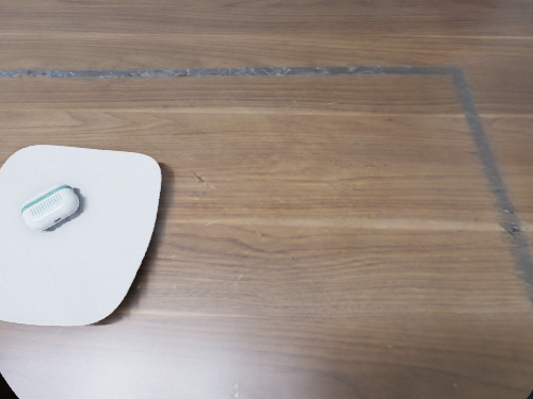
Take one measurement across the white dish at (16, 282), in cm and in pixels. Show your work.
Real size ≈ 21.9 cm
Opposite edges: (34, 324), (64, 145)
Size in pixels = √((64 − 34)² + (324 − 145)²) = 181 px
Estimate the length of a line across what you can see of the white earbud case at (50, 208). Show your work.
Real size ≈ 4.2 cm
Opposite edges: (41, 191), (58, 222)
Size in pixels = √((58 − 41)² + (222 − 191)²) = 35 px
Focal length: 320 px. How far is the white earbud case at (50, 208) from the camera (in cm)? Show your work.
Distance = focal length × real size ÷ size in pixels = 320 × 4.2 ÷ 35 = 38.4 cm
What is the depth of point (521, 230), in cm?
38.0
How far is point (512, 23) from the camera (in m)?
0.55
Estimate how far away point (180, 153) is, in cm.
44.0
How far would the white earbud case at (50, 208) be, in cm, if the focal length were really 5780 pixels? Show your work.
Distance = focal length × real size ÷ size in pixels = 5780 × 4.2 ÷ 35 = 693.6 cm
